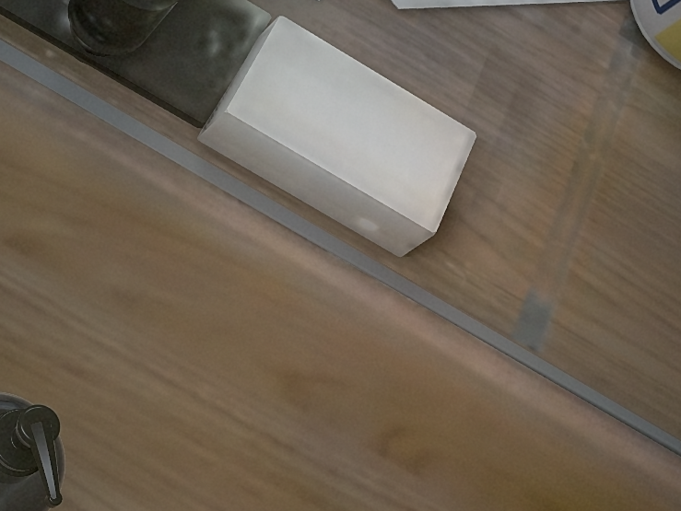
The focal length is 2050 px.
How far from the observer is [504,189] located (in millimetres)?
1265

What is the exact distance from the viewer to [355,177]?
3.834 ft

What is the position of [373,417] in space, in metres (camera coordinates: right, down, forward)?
(0.018, 0.090, 1.133)

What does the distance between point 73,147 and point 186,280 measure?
9.4 centimetres

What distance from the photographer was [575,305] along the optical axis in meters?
1.26

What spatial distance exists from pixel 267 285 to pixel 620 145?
29.9cm

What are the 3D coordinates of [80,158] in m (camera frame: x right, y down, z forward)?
(-0.141, -0.052, 1.107)

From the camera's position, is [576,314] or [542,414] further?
[576,314]

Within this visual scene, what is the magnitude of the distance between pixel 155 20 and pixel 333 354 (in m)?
0.21

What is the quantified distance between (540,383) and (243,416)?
189 millimetres

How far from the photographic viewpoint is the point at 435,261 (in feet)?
4.03

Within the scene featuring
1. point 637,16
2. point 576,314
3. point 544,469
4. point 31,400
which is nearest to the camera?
point 31,400

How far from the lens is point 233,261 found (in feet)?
3.70

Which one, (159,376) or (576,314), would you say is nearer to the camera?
(159,376)

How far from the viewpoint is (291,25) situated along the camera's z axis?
3.880 ft

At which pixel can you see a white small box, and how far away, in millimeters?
(360, 172), 1171 millimeters

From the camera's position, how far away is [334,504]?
1.11 m

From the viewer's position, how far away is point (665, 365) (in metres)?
1.27
